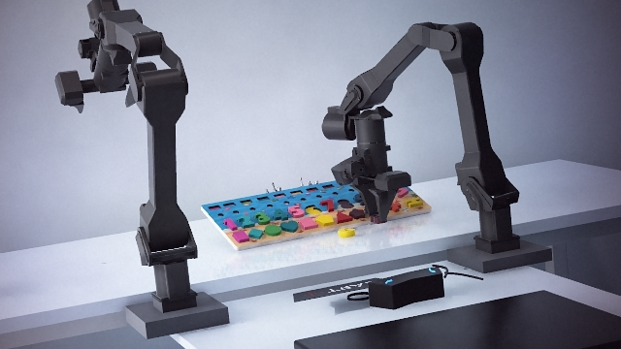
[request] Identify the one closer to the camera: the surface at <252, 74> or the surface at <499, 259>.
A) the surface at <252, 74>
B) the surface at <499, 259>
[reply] B
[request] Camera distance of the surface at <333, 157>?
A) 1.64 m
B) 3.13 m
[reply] B
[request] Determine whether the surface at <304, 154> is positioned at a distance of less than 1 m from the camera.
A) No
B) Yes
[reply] A
